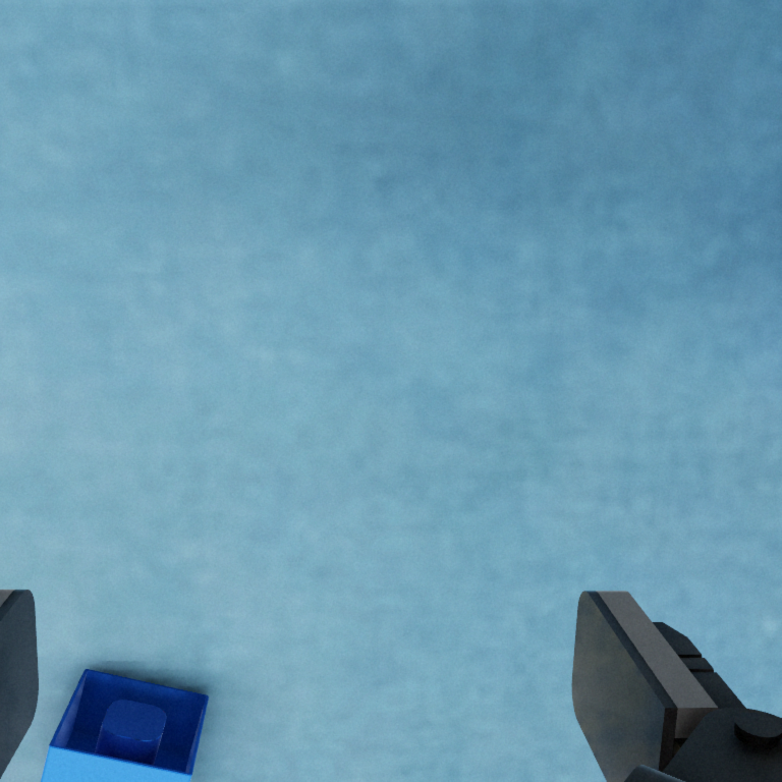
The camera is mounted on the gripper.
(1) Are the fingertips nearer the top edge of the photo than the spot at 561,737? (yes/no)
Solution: Yes.
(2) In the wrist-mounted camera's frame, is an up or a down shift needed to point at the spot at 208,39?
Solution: up
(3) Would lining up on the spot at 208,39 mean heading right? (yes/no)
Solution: No.
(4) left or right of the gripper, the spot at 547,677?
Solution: right
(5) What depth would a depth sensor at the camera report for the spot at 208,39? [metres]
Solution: 0.384
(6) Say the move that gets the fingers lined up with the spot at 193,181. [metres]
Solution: 0.055 to the left, 0.078 up
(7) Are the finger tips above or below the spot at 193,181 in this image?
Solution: Below.
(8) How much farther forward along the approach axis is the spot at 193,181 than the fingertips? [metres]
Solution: 0.274
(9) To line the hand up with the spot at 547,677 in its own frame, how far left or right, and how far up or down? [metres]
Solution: 0.114 to the right, 0.173 down
